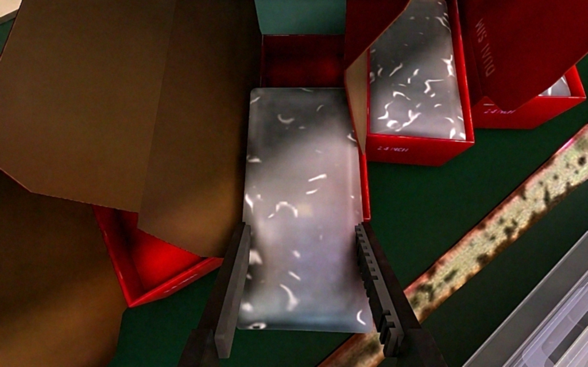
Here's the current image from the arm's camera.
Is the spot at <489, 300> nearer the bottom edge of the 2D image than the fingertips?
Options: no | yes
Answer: yes
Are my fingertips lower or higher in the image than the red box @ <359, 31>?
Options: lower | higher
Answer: lower
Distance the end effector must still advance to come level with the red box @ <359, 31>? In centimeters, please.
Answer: 1.3cm.
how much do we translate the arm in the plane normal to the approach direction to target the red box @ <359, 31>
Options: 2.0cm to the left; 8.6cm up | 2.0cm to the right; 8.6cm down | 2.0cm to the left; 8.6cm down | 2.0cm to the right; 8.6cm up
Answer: 2.0cm to the right; 8.6cm up
